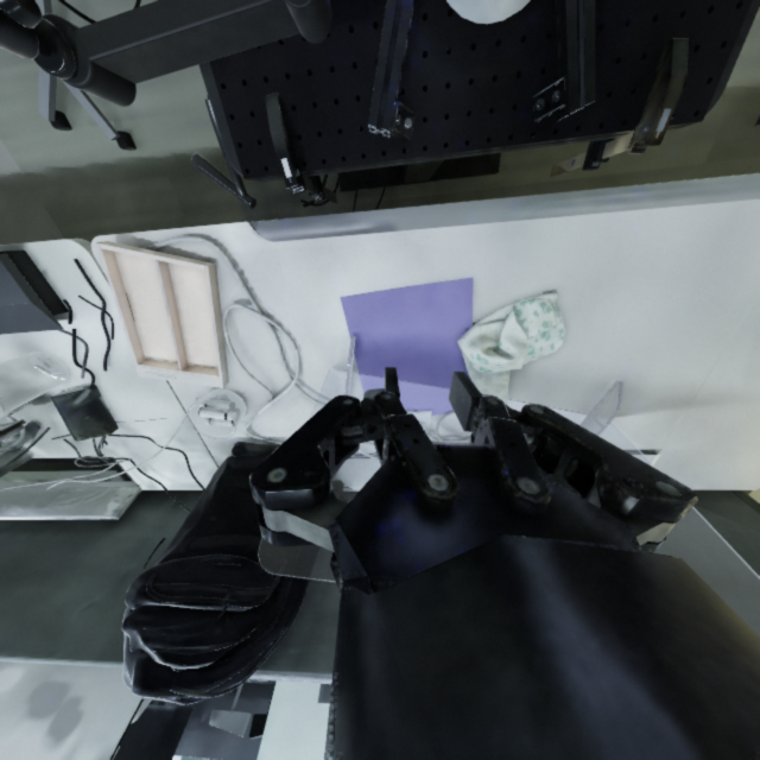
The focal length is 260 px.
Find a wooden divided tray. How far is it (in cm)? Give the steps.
Pixel: (158, 292)
Opposite edges: (156, 251), (170, 380)
Span in pixels = √((170 - 156)² + (380 - 251)²) = 130 px
Actual span ≈ 28.1 cm
Distance from the camera = focal length · actual span / span in pixels = 260 · 28.1 / 130 = 56.2 cm
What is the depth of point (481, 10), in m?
0.270
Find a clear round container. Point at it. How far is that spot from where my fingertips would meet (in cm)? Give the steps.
Where the fingertips would meet: at (424, 382), depth ≈ 17.2 cm
Clear round container: at (233, 409), depth ≈ 62.4 cm
Forward = object depth - fingertip depth = 62.4 - 17.2 = 45.2 cm
Right of the fingertips ≈ -38.5 cm
Down from the fingertips ≈ 6.9 cm
Distance = √(forward² + right² + down²) = √(45.2² + (-38.5)² + 6.9²) = 59.8 cm
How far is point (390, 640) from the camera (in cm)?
3.7
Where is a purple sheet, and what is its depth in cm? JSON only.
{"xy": [435, 325], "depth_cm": 53.8}
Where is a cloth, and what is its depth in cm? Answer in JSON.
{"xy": [504, 350], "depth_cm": 50.7}
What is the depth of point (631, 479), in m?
0.082
